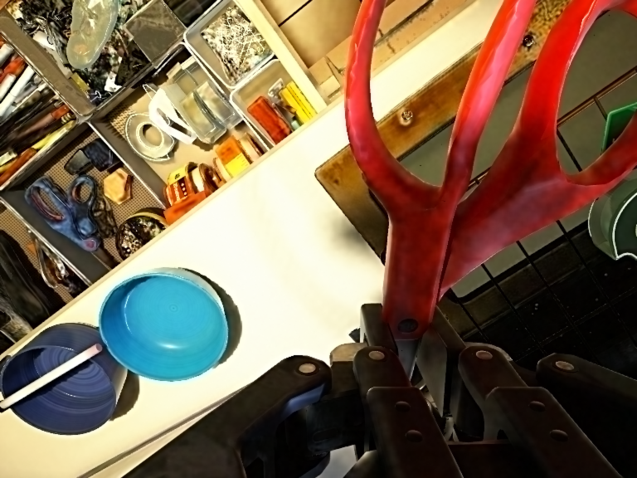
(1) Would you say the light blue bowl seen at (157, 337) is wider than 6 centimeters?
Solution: Yes
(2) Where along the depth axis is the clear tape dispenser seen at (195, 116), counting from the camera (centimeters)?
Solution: Maybe 54.0 centimeters.
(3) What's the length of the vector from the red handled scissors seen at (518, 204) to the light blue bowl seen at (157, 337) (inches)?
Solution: Roughly 17.2 inches.
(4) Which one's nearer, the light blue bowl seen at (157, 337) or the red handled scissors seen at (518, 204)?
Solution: It's the red handled scissors.
